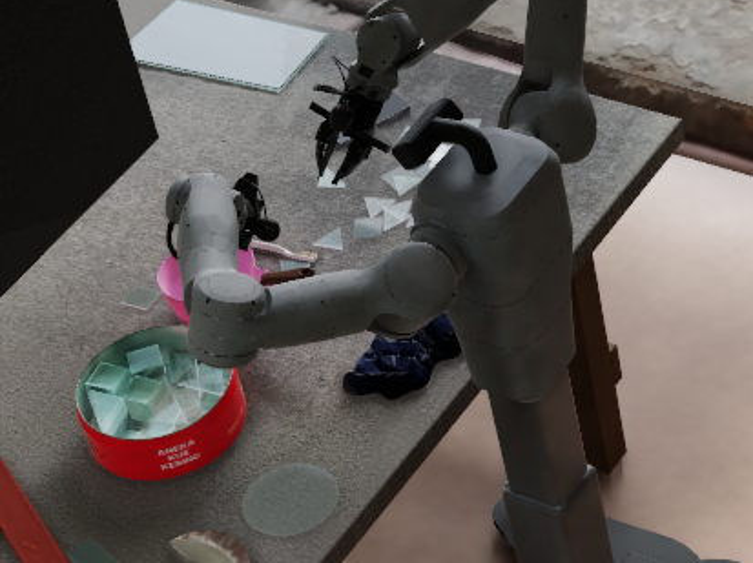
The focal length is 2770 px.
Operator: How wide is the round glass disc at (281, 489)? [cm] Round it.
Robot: 15 centimetres
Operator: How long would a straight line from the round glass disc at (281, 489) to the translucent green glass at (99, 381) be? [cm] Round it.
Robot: 37 centimetres
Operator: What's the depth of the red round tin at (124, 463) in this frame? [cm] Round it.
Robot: 436 centimetres
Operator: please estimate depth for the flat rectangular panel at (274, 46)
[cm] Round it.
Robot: 517 centimetres
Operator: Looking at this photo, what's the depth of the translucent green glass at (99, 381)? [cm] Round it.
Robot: 445 centimetres
